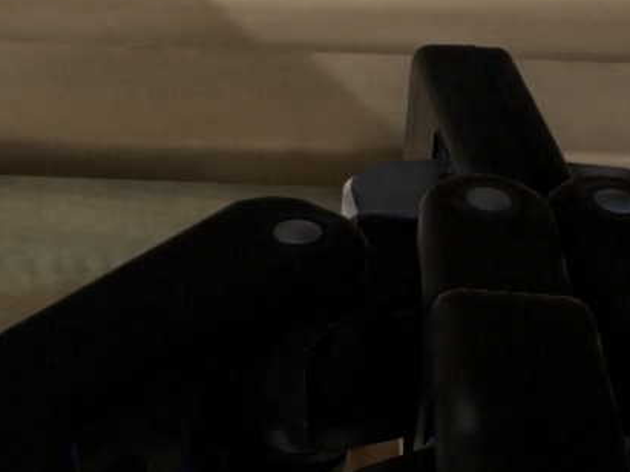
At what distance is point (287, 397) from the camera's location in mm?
123

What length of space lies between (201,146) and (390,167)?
4.7 cm

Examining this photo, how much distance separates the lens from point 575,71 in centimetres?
20.2

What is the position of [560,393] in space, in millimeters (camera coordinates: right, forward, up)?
(16, 94, -10)

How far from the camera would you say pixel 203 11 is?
8.34 inches

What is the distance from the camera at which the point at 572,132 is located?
19.1 centimetres

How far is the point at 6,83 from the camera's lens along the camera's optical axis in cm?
18.9

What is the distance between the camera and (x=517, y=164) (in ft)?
0.453

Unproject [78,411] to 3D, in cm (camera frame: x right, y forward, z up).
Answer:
(-1.7, 9.8, -1.2)

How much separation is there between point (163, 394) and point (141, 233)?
6.3 cm

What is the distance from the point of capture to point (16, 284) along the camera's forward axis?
16.0 centimetres

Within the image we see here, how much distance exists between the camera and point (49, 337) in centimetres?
10.4

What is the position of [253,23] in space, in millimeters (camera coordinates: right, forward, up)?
(-9, 211, 33)

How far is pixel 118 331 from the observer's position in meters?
0.105

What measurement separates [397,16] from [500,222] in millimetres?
99
